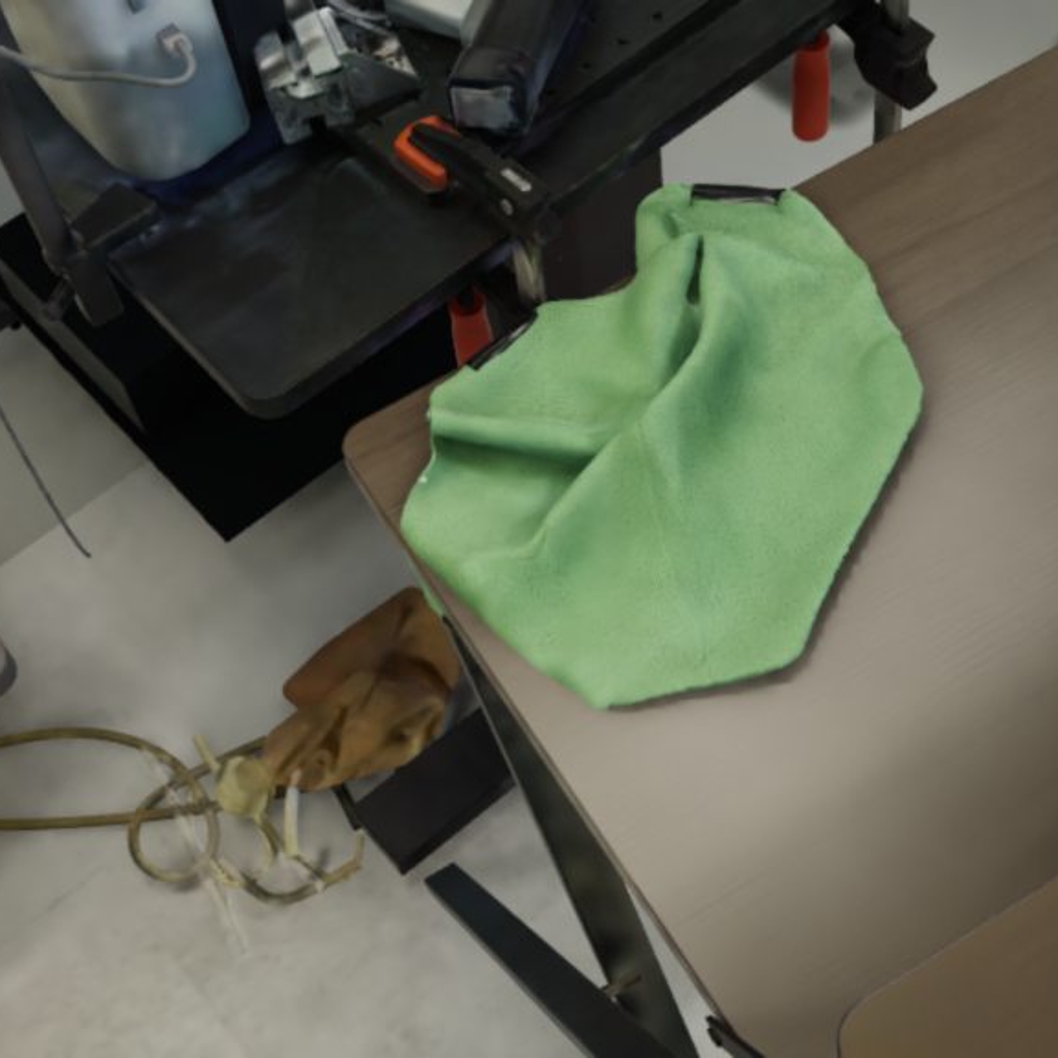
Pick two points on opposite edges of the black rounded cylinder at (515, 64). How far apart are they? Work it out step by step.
Real size ≈ 4.7 cm
Opposite edges: (461, 42), (545, 77)
Apparent size = √((545 - 461)² + (77 - 42)²) = 91 px
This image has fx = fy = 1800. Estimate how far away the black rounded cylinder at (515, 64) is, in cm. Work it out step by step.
Distance from the camera = focal length · real size / apparent size = 1800 · 4.7 / 91 = 93.0 cm
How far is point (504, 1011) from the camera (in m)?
1.45
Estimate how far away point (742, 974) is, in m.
0.72
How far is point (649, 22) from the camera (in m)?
0.95
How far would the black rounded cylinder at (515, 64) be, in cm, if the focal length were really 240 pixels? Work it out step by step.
Distance from the camera = focal length · real size / apparent size = 240 · 4.7 / 91 = 12.4 cm
